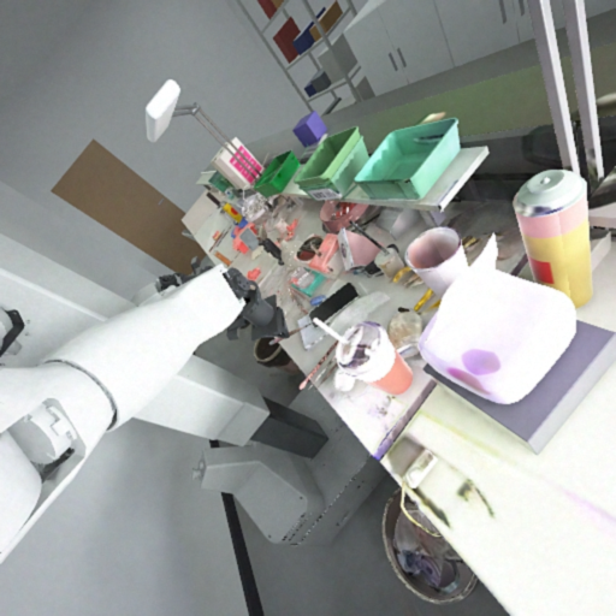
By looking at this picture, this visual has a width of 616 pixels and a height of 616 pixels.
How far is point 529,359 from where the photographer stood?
29.6 cm

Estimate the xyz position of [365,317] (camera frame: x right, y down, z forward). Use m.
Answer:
(0.135, 0.021, 0.663)

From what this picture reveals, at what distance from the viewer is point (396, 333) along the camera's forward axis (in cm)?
56.5

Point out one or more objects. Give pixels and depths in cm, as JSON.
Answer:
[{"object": "green bin", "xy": [404, 176], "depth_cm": 60.8}, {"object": "drink cup", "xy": [388, 371], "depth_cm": 44.4}, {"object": "canister", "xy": [550, 249], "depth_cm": 33.3}]

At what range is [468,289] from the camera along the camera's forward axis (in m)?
0.339

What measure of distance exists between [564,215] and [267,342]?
5.811ft

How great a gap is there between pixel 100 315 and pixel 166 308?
38.3 centimetres

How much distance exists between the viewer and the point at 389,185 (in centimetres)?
55.4

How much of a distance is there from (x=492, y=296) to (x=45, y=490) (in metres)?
0.471

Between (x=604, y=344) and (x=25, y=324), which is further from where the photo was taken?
(x=25, y=324)

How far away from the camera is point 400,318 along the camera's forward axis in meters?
0.576

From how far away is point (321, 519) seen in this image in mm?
1067

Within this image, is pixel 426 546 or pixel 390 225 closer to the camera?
pixel 390 225

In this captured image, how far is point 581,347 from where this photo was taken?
12.76 inches

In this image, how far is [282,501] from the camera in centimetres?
103.5

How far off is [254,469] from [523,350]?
107.4cm

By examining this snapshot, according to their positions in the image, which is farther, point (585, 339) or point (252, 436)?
point (252, 436)

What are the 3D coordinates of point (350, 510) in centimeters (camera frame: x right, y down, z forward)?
(17.4, 82.6, 114.6)
